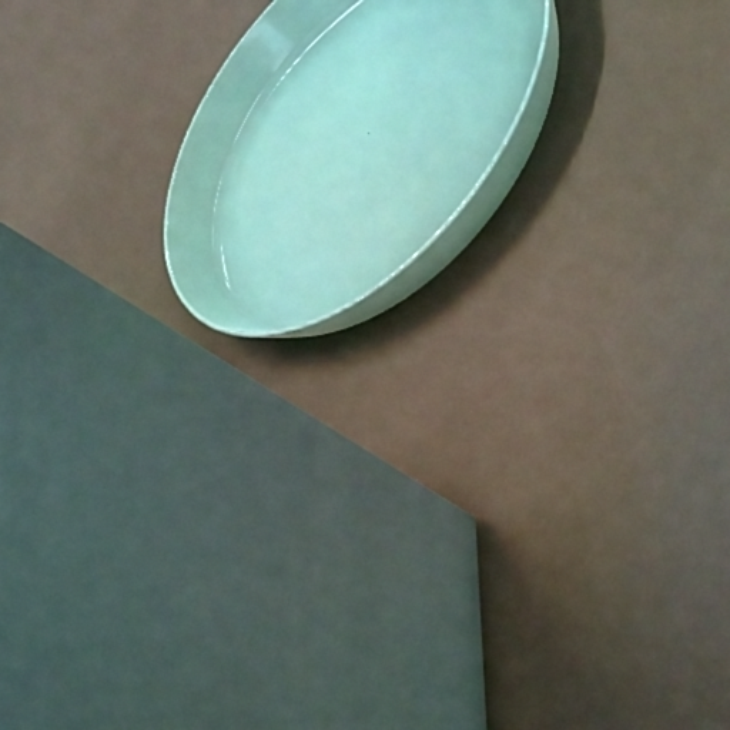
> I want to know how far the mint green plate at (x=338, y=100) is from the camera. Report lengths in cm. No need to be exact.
Its depth is about 63 centimeters.
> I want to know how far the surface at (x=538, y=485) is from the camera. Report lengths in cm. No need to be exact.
Its depth is about 47 centimeters.
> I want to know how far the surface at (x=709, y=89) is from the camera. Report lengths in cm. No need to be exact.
Its depth is about 50 centimeters.
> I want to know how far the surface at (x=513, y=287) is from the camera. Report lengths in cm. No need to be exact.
Its depth is about 52 centimeters.
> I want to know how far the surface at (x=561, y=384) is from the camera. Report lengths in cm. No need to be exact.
Its depth is about 48 centimeters.
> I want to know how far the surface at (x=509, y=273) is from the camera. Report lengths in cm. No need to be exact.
Its depth is about 52 centimeters.
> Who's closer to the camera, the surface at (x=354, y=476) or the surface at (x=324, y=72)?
Closer: the surface at (x=354, y=476)
